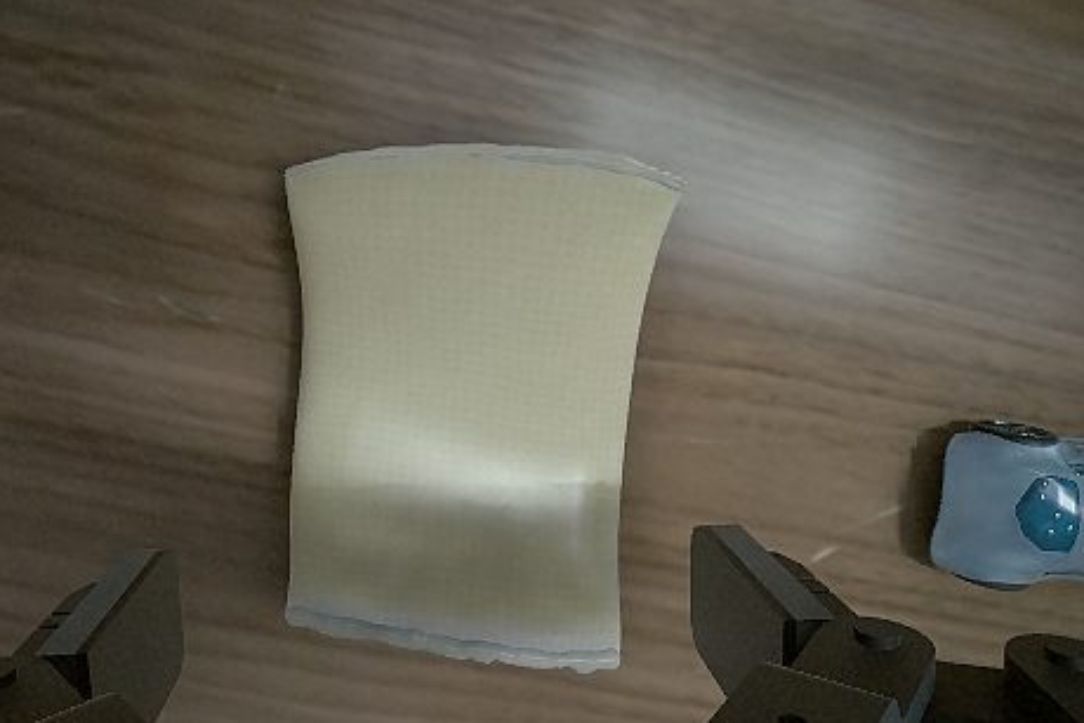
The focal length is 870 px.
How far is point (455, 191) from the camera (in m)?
0.162
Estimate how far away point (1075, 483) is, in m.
0.174
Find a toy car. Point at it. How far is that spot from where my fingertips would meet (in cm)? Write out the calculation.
Where the fingertips would meet: pixel (436, 577), depth ≈ 15.1 cm
Toy car: pixel (1073, 491), depth ≈ 17.4 cm
Forward = object depth − fingertip depth = 17.4 − 15.1 = 2.3 cm
Right of the fingertips ≈ 12.8 cm
Down from the fingertips ≈ -1.1 cm
Total distance = √(forward² + right² + down²) = √(2.3² + 12.8² + (-1.1)²) = 13.1 cm
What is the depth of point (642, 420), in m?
0.191
